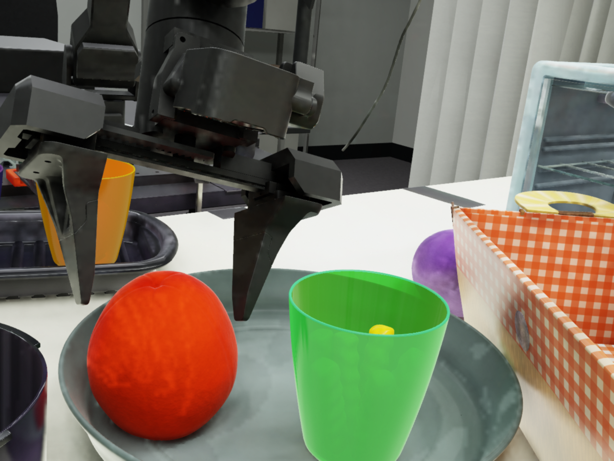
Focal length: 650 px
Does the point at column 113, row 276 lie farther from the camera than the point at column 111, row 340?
yep

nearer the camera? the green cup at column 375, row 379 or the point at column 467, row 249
The green cup at column 375, row 379 is the nearer one.

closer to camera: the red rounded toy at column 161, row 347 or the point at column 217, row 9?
The red rounded toy at column 161, row 347, by the look of it.

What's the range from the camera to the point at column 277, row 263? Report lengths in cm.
I'd estimate 60.2 centimeters.

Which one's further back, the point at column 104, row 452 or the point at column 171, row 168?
the point at column 171, row 168

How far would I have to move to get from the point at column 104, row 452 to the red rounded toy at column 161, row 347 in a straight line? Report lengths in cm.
It comes to 5.1 centimeters.

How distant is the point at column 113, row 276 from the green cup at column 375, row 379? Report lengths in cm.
They're about 27.9 centimeters apart.

